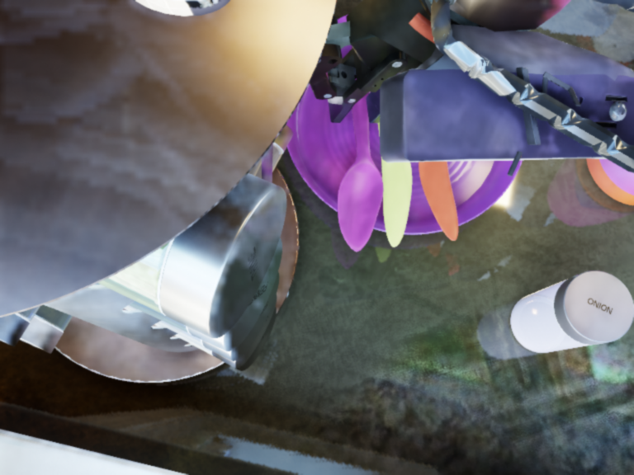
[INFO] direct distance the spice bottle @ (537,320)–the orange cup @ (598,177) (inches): 5.7
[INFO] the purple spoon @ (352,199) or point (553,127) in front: point (553,127)
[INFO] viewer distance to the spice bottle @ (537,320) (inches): 16.6
